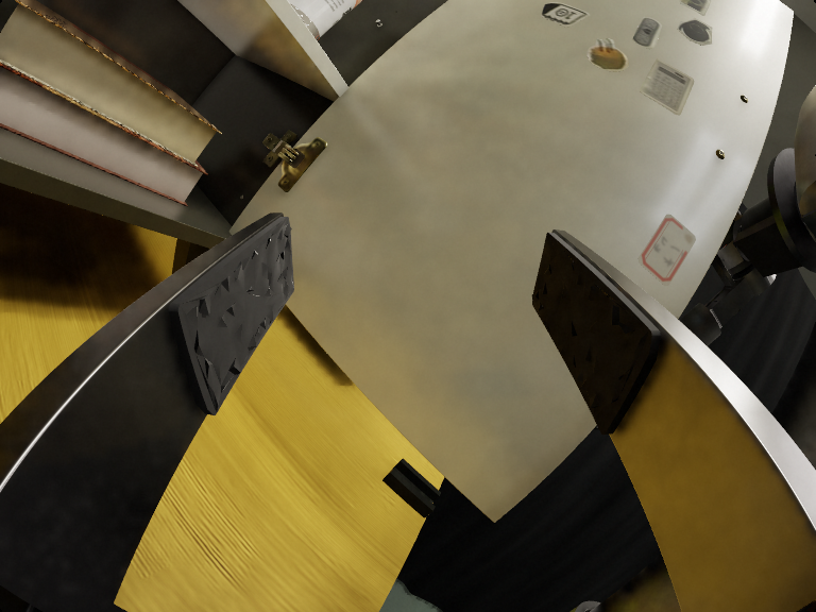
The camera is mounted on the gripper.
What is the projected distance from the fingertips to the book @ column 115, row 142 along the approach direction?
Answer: 0.140 metres.
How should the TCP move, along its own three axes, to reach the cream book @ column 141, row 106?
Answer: Left: 0.224 metres, up: 0.085 metres, forward: 0.156 metres.
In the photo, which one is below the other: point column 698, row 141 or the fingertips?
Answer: The fingertips.
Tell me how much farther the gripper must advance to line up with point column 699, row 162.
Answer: 0.144 metres.
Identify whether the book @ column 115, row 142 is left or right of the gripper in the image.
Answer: Left.
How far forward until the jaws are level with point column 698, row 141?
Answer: 0.154 metres.
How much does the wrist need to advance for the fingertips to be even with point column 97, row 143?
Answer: 0.126 metres.
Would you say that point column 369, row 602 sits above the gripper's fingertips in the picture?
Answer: No.
